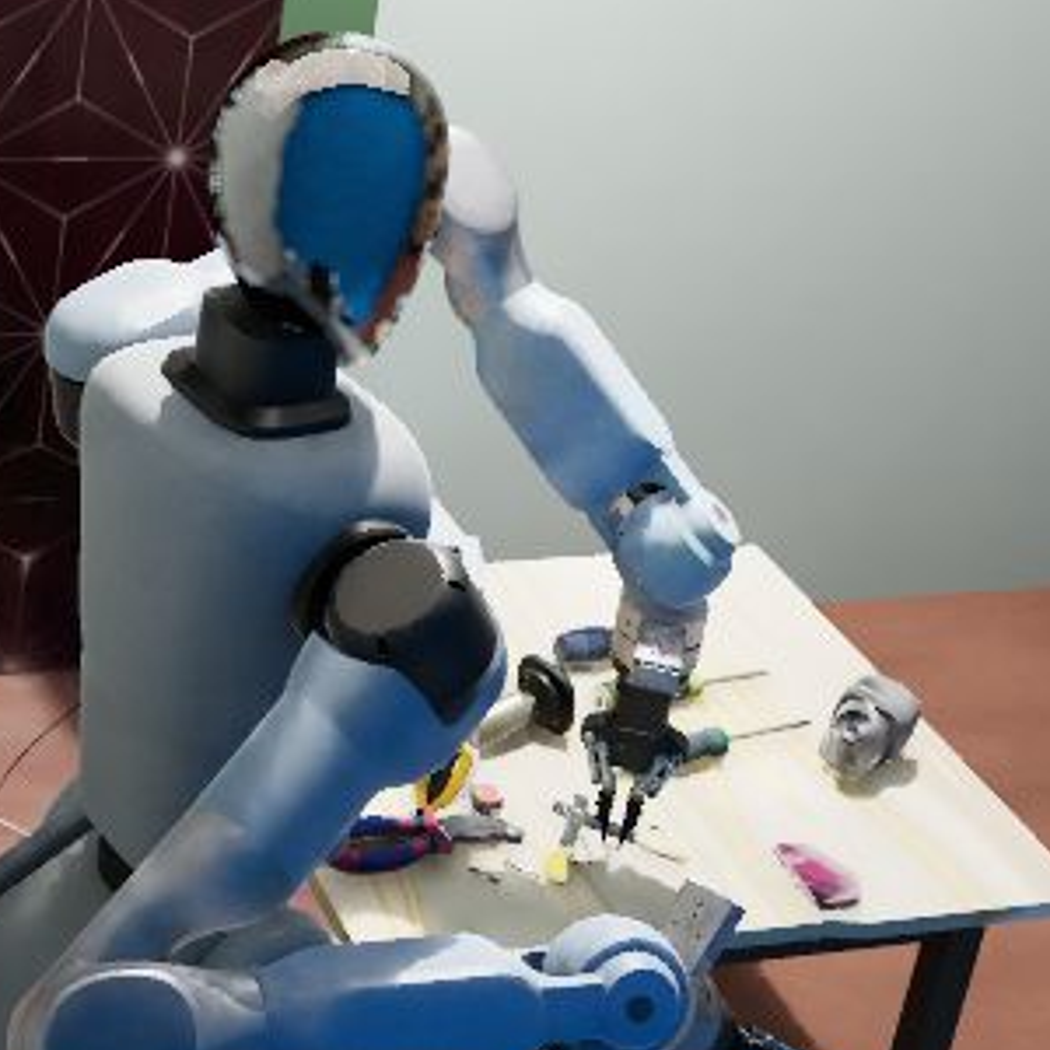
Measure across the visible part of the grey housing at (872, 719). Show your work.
Physical span ≈ 10.6 cm
Edges: (843, 779), (892, 682)
Apparent span = √((892 − 843)² + (779 − 682)²) = 109 px
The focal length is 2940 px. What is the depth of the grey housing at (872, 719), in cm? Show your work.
Depth = focal length × physical span / apparent span = 2940 × 10.6 / 109 = 285.9 cm
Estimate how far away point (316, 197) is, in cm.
197.1
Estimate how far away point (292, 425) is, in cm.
203.9
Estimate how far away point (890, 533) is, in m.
4.068
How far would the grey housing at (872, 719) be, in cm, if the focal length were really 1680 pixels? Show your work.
Depth = focal length × physical span / apparent span = 1680 × 10.6 / 109 = 163.4 cm
